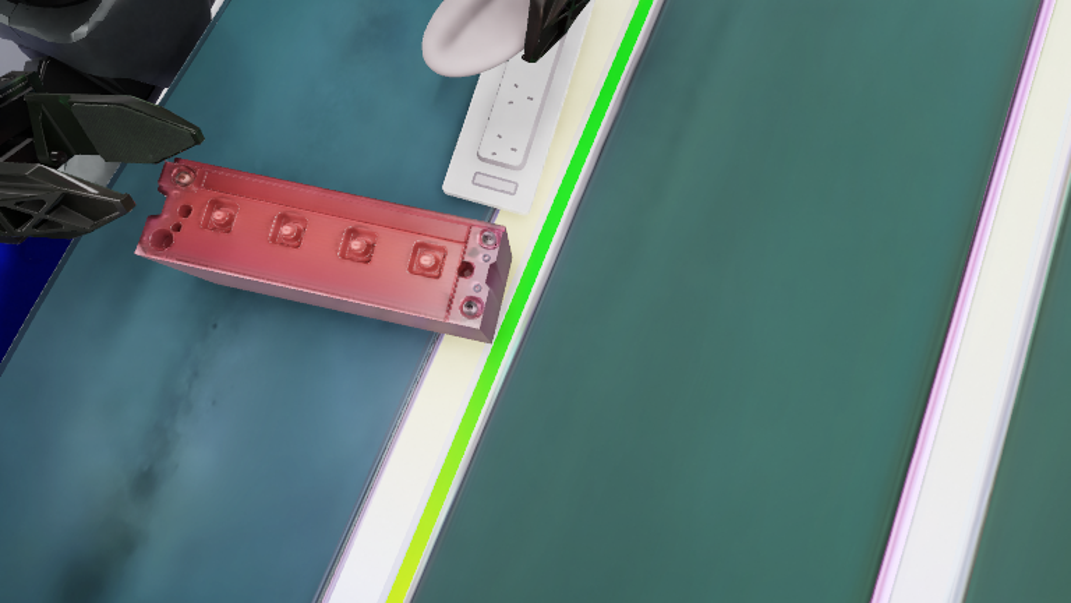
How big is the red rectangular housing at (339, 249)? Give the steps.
Real size ~ 17.6 cm
Opposite edges: (161, 211), (506, 286)
Size in pixels = sqrt((506 - 161)**2 + (286 - 211)**2) = 353 px
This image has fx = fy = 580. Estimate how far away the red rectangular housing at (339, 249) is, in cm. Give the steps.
Depth = focal length * real size / size in pixels = 580 * 17.6 / 353 = 28.9 cm
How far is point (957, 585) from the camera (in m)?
0.317
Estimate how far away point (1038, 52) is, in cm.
37.5
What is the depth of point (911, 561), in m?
0.318
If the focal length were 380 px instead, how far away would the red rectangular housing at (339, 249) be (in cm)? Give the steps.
Depth = focal length * real size / size in pixels = 380 * 17.6 / 353 = 18.9 cm
